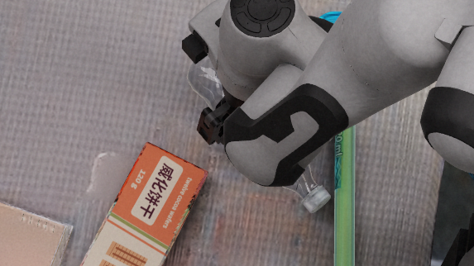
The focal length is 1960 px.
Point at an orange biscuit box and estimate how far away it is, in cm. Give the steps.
Location: (141, 214)
Edges: (101, 225), (166, 257)
Apparent span = sqrt((166 - 101)**2 + (257 - 225)**2) = 72 px
Actual span ~ 8.7 cm
Depth = focal length * actual span / apparent span = 1960 * 8.7 / 72 = 236.8 cm
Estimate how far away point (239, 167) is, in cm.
209.2
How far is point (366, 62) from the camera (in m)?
1.826
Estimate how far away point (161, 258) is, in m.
2.330
